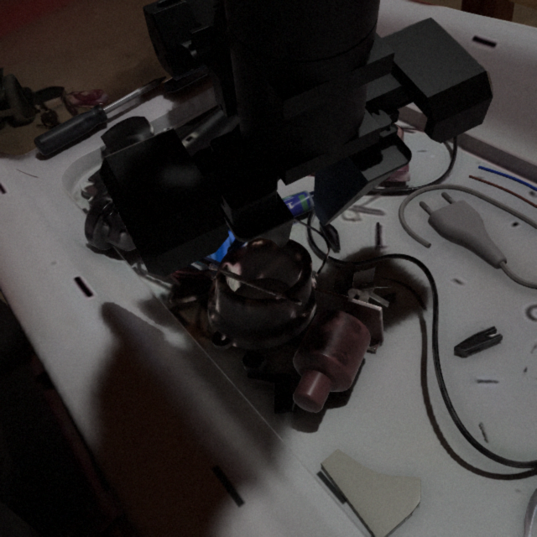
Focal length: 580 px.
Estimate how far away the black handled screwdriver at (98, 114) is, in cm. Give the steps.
True size ≈ 14.8 cm
Edge pixels: (37, 148), (165, 77)
Apparent size = √((165 - 37)² + (148 - 77)²) = 146 px
Depth = focal length × true size / apparent size = 580 × 14.8 / 146 = 58.8 cm
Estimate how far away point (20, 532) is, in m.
0.478
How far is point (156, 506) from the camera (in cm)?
23.7
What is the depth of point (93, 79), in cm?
172.0
